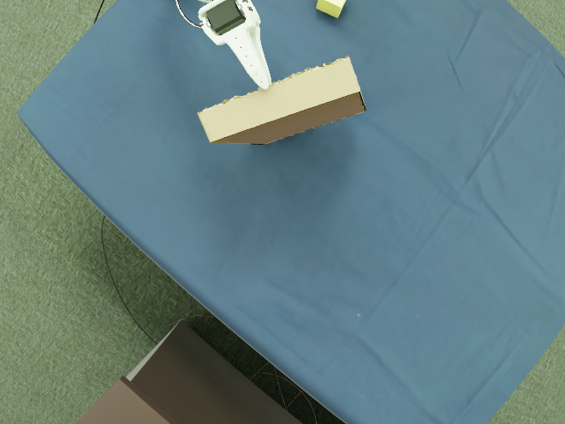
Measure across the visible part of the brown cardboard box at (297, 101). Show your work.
True size ≈ 16.3 cm
Edges: (205, 132), (357, 82)
Size in pixels = √((357 − 205)² + (132 − 82)²) = 160 px
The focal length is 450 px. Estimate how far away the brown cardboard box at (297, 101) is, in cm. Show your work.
Distance from the camera = focal length × true size ÷ size in pixels = 450 × 16.3 ÷ 160 = 45.8 cm
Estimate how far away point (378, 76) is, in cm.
69.1
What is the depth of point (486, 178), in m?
0.664
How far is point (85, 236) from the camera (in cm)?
144.7
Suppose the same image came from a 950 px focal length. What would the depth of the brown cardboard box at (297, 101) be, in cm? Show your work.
Distance from the camera = focal length × true size ÷ size in pixels = 950 × 16.3 ÷ 160 = 96.8 cm
